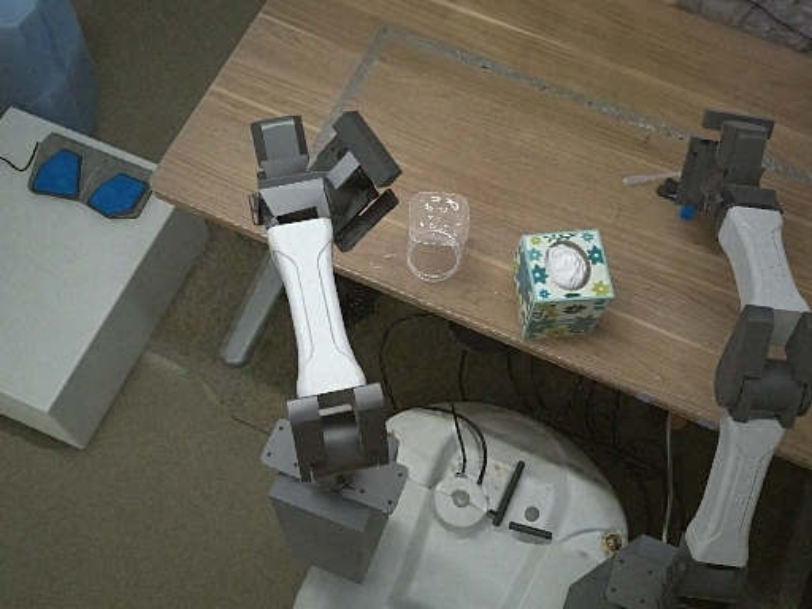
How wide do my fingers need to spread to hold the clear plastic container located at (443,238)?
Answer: about 0.1 m
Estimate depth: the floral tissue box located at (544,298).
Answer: about 1.3 m
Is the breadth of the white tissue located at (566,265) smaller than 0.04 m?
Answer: no
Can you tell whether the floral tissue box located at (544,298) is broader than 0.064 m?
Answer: yes
